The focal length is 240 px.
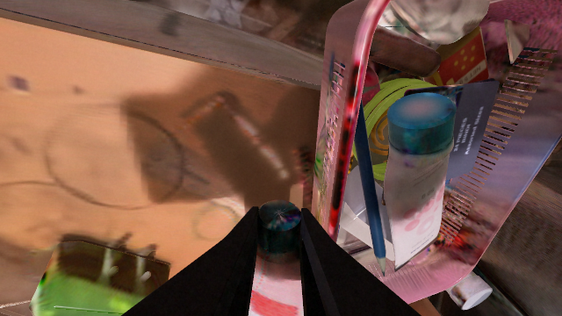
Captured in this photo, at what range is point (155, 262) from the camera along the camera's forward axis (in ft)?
0.601

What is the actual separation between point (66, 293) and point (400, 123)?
0.642ft

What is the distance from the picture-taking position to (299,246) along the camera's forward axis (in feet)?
0.369

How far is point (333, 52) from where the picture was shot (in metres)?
0.119

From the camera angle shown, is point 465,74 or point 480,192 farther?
point 480,192

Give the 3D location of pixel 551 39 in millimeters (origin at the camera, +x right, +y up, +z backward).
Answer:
(153, 67, -136)

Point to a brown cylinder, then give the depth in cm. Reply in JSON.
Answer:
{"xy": [404, 61], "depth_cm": 13.5}

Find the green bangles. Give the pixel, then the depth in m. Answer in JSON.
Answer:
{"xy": [369, 109], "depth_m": 0.144}

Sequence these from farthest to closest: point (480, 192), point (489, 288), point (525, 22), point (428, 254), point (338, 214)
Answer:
point (489, 288) > point (428, 254) > point (480, 192) > point (525, 22) > point (338, 214)

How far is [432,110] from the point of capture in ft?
0.333

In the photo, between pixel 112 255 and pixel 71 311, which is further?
pixel 112 255

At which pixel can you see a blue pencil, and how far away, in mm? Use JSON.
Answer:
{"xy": [378, 227], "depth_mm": 149}

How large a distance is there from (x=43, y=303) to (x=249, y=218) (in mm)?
128

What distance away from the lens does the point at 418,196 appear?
0.435 ft

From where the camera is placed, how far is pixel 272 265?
0.375 feet

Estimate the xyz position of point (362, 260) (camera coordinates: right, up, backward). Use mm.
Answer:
(79, -99, -233)

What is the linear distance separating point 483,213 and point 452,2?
15.8cm

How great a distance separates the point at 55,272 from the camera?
140 millimetres

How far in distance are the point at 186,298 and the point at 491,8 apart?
21.2cm

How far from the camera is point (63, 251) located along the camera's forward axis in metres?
0.150
